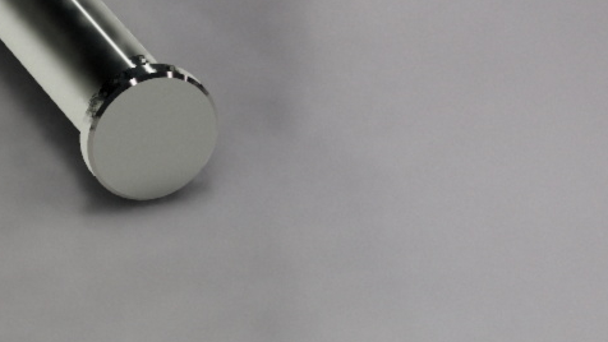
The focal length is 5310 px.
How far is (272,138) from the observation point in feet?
2.004

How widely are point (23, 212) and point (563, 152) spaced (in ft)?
0.206

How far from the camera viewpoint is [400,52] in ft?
2.065

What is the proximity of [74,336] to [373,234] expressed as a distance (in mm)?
39

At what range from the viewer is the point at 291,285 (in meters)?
0.581

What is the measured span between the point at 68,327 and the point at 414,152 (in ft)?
0.180

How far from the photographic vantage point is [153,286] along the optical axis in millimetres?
581

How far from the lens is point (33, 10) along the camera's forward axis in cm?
61.3

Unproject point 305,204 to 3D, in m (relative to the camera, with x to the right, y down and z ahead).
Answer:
(0.000, 0.004, 0.597)

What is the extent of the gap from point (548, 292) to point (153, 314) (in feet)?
0.142

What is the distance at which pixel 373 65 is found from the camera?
0.626 meters

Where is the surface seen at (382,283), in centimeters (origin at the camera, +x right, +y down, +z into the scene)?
(0.9, 1.2, 58.2)

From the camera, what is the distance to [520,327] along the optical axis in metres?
0.574

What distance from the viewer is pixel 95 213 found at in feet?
1.953

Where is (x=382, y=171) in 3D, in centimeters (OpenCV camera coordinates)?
(0.9, 0.0, 60.4)

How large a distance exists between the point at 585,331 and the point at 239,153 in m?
0.055

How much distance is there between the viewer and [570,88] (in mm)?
622

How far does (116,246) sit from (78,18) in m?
0.032
